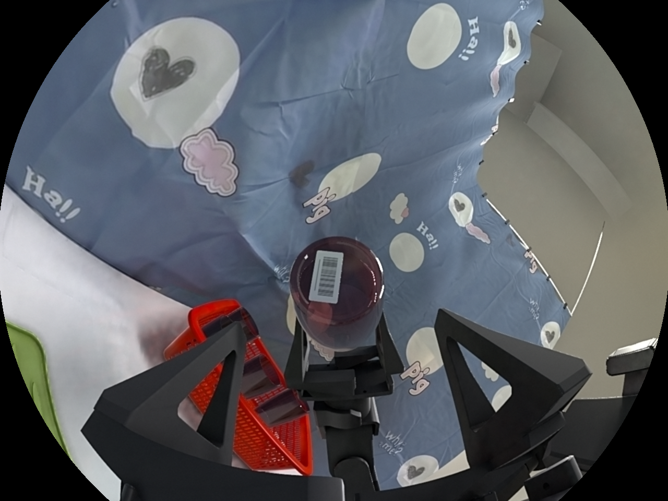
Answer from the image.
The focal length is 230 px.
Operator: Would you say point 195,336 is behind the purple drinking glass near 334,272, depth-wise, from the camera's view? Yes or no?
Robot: Yes.
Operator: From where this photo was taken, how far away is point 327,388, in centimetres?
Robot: 20.5 cm.
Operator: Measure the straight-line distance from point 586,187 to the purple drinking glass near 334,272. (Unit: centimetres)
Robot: 186.4 cm.
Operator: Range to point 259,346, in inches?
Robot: 19.8 in.
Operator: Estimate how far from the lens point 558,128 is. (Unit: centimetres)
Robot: 81.4 cm.
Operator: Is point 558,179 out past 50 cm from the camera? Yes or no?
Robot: Yes.
